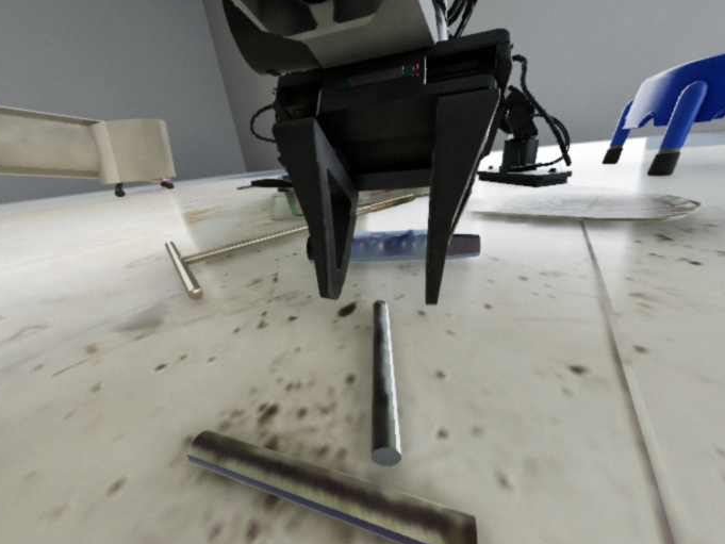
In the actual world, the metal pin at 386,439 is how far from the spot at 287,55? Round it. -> about 8 inches
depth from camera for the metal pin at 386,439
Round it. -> about 3 inches
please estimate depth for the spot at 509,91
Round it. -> about 18 inches
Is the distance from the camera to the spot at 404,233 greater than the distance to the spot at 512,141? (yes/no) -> no
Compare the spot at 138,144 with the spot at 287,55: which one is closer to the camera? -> the spot at 138,144
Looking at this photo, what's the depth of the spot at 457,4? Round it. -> about 6 inches
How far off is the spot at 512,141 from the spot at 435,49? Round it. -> about 21 inches
